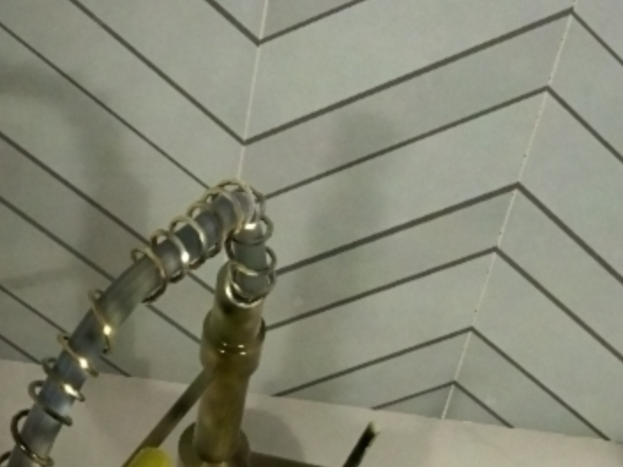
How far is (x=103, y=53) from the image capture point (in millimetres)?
1255

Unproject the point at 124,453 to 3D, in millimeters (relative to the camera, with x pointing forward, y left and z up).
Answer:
(1481, 114, -134)

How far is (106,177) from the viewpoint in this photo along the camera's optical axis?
1343 mm

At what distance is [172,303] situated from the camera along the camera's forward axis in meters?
1.44

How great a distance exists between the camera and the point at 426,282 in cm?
140.1

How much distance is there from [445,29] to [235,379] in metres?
0.23

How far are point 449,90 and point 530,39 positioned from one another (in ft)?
0.20

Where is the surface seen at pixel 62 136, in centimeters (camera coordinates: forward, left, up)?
(131.6, 13.4, 5.2)

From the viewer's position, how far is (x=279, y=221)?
136.3 cm

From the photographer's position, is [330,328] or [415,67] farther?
[330,328]

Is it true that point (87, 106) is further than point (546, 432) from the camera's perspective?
No

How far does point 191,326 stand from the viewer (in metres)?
1.46

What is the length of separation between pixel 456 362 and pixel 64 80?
0.33 m

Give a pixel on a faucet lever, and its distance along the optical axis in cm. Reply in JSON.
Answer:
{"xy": [357, 452], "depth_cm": 136.3}

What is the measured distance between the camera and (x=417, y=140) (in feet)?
4.24

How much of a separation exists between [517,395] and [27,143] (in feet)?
1.18

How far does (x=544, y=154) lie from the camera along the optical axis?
1.29 meters

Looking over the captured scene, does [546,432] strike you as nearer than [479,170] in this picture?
No
